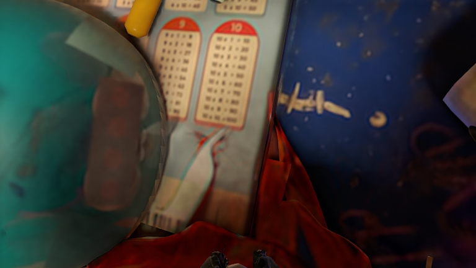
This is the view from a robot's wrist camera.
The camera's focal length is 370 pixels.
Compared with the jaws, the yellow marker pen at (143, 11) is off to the left.
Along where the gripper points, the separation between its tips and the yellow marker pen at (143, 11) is 5.3 inches.
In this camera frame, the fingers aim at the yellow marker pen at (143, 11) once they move up.
